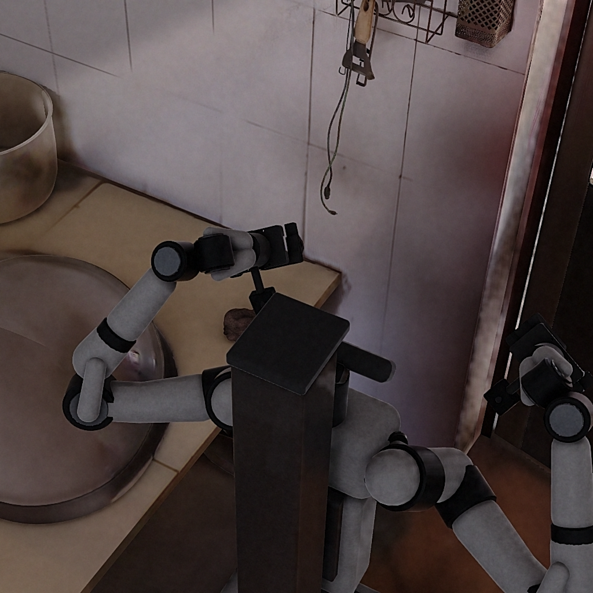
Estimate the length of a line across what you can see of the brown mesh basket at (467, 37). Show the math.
Real span ≈ 8.9 cm
Edge pixels: (457, 18), (509, 25)
Span in pixels = sqrt((509 - 457)^2 + (25 - 18)^2) = 52 px
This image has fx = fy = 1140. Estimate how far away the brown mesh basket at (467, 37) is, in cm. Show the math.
Distance = focal length * real span / span in pixels = 1140 * 8.9 / 52 = 195.1 cm
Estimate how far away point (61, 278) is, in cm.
228.4
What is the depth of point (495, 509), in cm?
170.8
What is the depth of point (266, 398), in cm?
141.1
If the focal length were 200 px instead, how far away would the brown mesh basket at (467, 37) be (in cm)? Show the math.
Distance = focal length * real span / span in pixels = 200 * 8.9 / 52 = 34.2 cm
